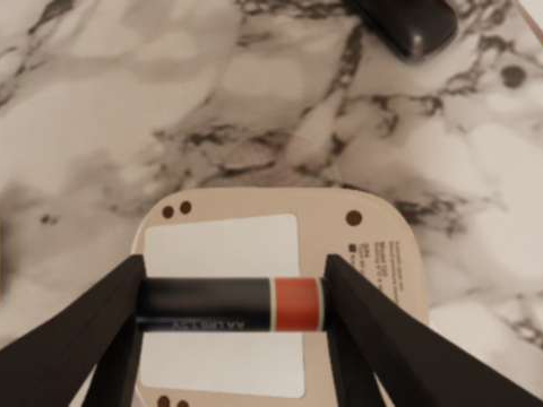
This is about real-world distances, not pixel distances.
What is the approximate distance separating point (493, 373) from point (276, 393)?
10.5cm

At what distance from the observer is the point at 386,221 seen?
5.88 inches

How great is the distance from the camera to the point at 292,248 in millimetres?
159

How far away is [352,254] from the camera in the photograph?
15.1cm

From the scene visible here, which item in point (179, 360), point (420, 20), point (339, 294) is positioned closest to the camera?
point (339, 294)

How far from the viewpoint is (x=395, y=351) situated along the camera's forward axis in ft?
0.22

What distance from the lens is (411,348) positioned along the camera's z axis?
0.216 feet

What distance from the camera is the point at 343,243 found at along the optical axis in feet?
0.50

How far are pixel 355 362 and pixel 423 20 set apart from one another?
0.20 meters

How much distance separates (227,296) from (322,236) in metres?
0.06

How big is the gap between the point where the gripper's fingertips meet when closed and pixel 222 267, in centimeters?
5.7

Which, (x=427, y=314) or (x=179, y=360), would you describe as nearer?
(x=427, y=314)

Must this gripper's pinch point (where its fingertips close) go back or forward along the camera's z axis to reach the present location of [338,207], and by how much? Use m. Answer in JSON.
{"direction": "forward", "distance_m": 0.045}

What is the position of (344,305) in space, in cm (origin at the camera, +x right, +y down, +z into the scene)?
(1.6, 2.3, 9.2)

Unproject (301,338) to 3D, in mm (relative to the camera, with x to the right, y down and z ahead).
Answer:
(11, 49, 151)

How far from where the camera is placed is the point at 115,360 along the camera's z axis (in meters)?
0.09

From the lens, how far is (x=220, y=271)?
0.549ft

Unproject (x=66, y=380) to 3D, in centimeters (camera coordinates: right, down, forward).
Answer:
(-3.2, 2.7, 6.3)

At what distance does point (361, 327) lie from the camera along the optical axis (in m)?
0.08

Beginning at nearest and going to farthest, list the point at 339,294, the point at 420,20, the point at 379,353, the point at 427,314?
the point at 379,353 → the point at 339,294 → the point at 427,314 → the point at 420,20

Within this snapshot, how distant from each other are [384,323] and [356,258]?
0.255ft

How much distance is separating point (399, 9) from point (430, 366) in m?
0.22

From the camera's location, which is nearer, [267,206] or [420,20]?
[267,206]

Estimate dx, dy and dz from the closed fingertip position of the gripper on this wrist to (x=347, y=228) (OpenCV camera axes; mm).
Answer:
(38, -9, 42)

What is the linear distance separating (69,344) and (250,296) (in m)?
0.05

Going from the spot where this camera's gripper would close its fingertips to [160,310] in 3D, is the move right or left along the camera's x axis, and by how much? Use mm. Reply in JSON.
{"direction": "left", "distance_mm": 17}
